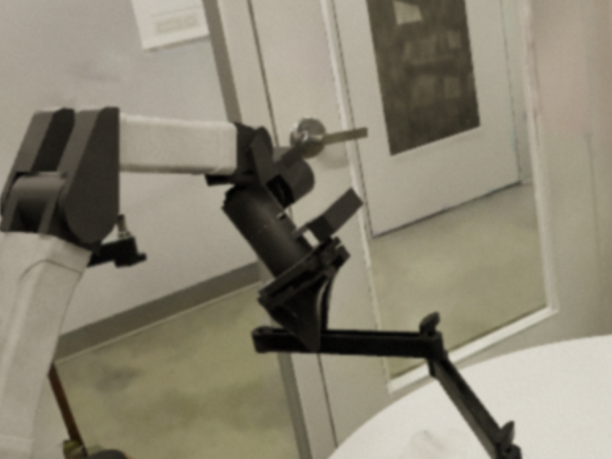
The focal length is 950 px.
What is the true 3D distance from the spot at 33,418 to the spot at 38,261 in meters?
0.137

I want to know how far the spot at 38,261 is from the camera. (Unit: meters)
0.840

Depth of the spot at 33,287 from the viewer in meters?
0.840

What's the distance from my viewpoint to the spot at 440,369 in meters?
1.046

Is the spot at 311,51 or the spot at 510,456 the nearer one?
spot at 510,456

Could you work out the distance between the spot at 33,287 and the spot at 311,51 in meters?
1.251

